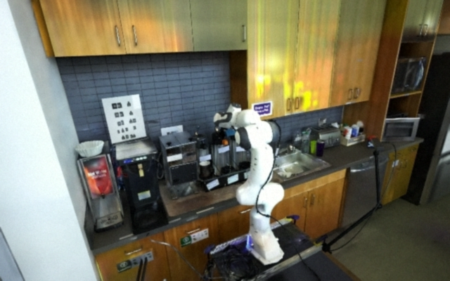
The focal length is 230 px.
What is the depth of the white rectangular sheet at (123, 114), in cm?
145.8
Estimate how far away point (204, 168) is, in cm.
175.0
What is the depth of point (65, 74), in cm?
148.9
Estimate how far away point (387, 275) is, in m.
1.994
